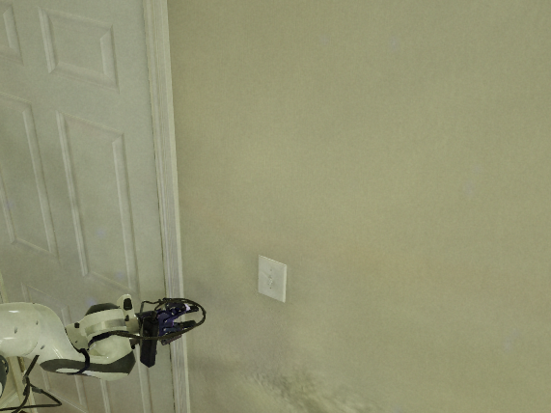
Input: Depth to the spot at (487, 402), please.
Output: About 1.51 metres.
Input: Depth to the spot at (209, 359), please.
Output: About 2.00 metres.
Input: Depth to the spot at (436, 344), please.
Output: About 1.51 metres.
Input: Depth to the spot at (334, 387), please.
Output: About 1.76 metres.
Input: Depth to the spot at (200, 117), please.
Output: About 1.54 metres.
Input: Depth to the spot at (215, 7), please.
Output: About 1.37 metres.
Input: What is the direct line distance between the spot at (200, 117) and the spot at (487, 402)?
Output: About 0.96 metres.
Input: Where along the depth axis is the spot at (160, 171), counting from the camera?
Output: About 1.69 metres.
